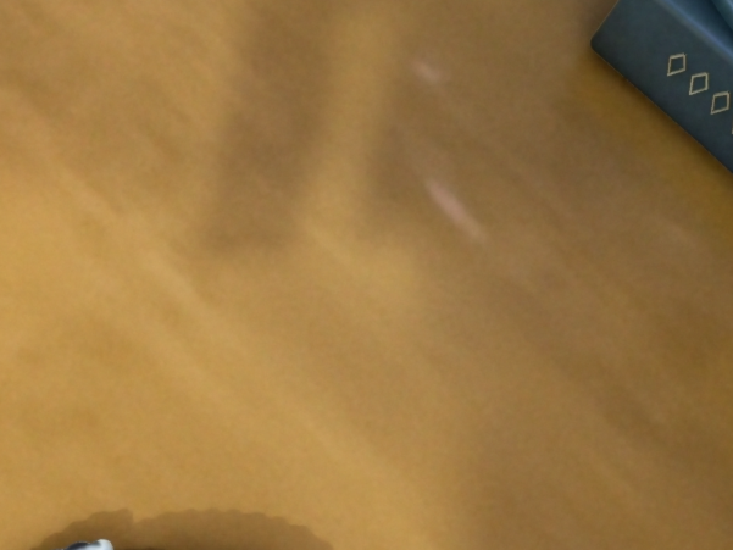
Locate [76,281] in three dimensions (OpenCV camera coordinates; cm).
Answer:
(-6.7, 0.1, 26.4)

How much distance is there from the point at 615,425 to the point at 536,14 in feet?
0.376

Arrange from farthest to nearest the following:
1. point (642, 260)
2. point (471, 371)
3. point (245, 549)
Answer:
point (642, 260), point (471, 371), point (245, 549)

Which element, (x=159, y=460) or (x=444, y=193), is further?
(x=444, y=193)

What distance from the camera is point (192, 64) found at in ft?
0.956

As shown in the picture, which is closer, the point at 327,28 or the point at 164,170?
the point at 164,170

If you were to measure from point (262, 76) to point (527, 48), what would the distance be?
0.073 meters

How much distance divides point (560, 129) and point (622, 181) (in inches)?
0.82

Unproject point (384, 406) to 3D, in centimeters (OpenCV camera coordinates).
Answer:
(0.4, 3.0, 26.7)

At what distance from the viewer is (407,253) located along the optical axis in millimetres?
283

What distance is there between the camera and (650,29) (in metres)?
0.298

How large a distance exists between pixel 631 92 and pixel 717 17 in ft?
0.104

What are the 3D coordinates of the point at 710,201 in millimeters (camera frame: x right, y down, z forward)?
(89, -19, 305)

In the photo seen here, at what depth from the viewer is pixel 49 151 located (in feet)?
0.902

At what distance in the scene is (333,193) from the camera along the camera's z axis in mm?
285

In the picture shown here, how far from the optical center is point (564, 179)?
0.299 m

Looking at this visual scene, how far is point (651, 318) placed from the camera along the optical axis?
0.289m

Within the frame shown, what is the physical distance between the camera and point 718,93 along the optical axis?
0.970ft

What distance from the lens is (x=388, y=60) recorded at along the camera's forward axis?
0.303 meters

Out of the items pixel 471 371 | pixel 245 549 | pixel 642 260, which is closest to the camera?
pixel 245 549

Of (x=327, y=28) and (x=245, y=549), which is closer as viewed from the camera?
(x=245, y=549)

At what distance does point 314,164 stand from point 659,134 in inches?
3.68

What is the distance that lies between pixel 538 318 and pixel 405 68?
0.074 meters
